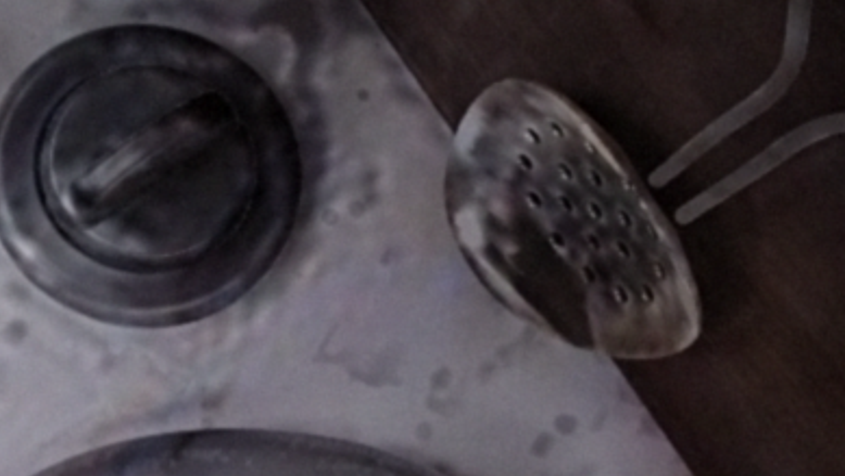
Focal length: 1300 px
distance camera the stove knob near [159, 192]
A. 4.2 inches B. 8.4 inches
B
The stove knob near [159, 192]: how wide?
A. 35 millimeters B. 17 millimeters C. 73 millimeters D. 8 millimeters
A
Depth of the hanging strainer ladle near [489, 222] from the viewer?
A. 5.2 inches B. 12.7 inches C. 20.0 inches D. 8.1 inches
D
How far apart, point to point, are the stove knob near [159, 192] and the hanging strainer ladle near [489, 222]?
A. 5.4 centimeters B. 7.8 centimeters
A
